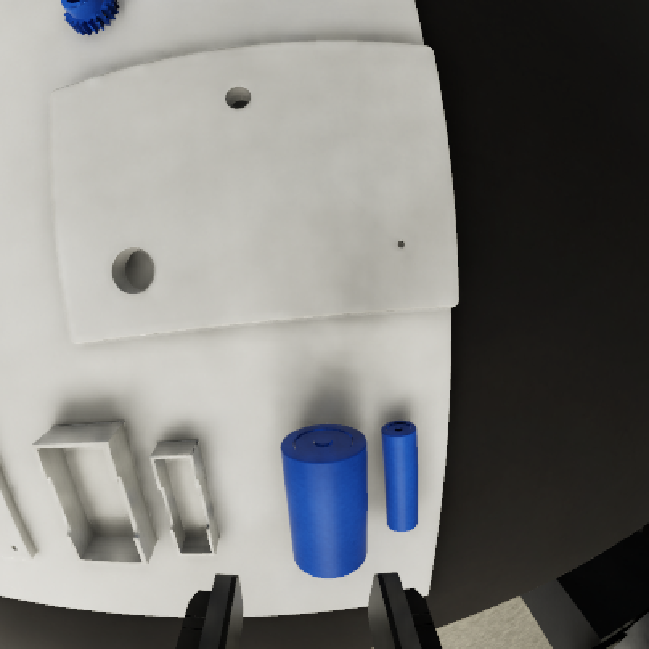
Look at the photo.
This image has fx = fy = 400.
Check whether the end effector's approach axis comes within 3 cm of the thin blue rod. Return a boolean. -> False
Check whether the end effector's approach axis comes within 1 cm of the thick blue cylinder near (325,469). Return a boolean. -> False
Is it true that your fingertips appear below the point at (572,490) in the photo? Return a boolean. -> True
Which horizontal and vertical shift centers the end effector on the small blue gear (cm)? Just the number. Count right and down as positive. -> -8.8, -20.6
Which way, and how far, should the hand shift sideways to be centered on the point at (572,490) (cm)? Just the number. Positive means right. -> +16.5
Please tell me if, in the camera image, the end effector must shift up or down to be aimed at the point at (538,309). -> up
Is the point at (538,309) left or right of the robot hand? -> right
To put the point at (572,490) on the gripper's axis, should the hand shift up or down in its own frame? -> down
